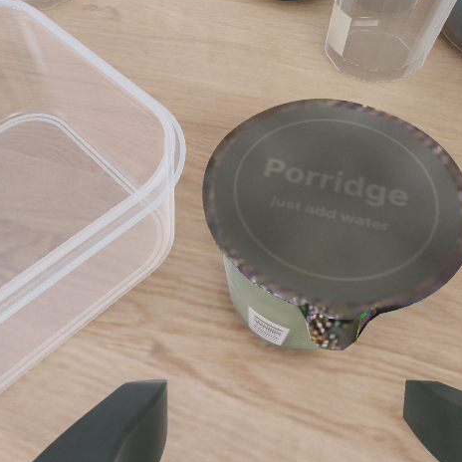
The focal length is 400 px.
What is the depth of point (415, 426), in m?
0.130
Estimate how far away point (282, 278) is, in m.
0.125
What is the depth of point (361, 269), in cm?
12.5
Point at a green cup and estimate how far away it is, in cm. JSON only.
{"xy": [371, 228], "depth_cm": 13.2}
